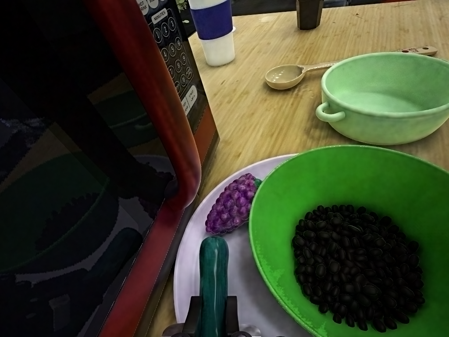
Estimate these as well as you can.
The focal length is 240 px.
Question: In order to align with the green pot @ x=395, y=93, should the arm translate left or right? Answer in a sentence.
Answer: For the green pot @ x=395, y=93, it's right.

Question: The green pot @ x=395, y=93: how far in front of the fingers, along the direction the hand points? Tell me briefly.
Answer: Estimated 7.4 inches.

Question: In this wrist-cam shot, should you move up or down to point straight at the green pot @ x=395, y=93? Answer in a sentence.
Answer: Move up in the image.

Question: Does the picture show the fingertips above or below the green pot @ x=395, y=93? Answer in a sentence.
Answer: The fingertips appear below the green pot @ x=395, y=93 in the picture.

